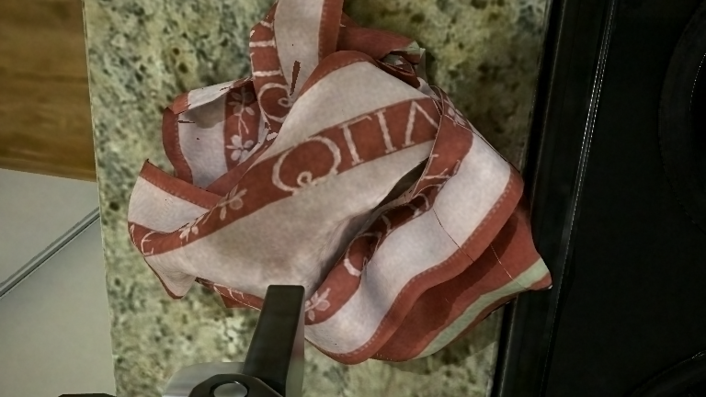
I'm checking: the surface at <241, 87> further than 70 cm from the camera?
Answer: No.
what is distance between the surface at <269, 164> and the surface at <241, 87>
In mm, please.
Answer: roughly 105 mm
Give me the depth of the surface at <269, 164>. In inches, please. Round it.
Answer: About 15 in from the camera.
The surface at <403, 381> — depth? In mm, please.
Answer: Approximately 538 mm.
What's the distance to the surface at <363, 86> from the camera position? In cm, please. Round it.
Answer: That's 39 cm.
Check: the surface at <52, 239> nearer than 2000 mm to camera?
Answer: Yes.
